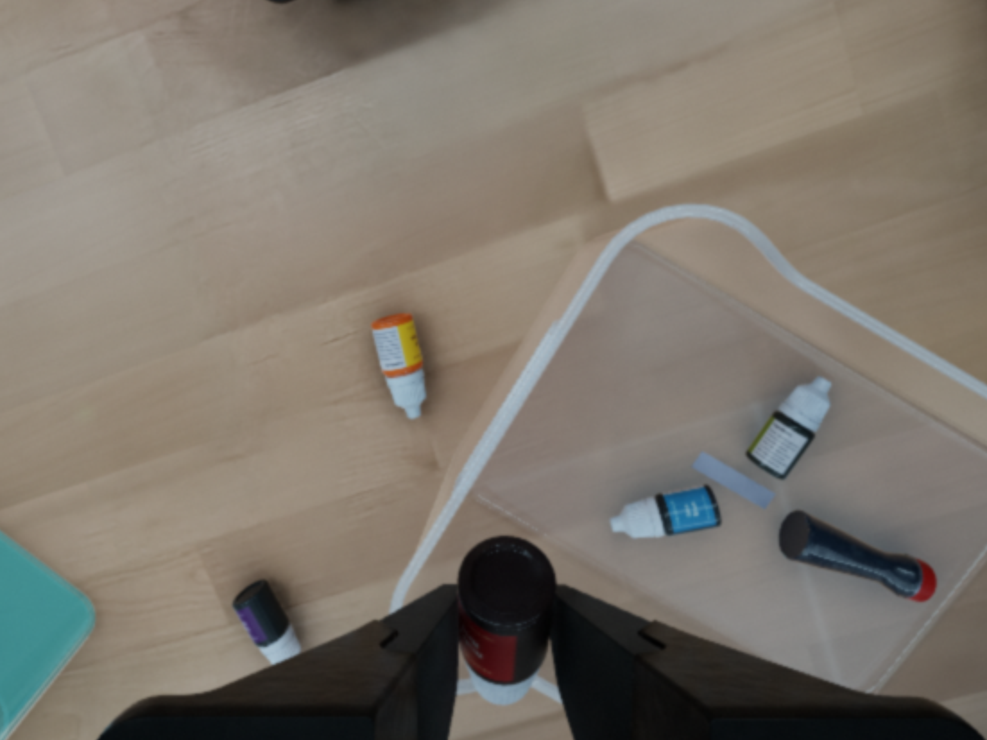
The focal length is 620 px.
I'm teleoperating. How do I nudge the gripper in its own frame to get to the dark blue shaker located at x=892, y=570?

Right by 7.0 in; down by 2.7 in; forward by 5.4 in

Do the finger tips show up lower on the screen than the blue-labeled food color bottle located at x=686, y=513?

Yes

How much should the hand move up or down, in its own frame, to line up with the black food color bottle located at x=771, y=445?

Down by 0.5 in

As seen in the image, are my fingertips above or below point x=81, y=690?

Above

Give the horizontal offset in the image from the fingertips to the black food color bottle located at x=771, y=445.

Right by 4.8 in

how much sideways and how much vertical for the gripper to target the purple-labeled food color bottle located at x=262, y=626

Left by 4.2 in; down by 4.2 in

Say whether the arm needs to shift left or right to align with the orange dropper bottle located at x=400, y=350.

Left

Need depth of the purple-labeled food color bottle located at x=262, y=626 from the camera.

11.8 in

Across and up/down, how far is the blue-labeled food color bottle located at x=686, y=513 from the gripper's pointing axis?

Right by 3.5 in; down by 1.7 in

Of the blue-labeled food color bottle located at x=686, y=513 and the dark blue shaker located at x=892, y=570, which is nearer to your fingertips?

The blue-labeled food color bottle

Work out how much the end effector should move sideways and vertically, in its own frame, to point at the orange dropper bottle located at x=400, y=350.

Left by 1.5 in; up by 1.1 in

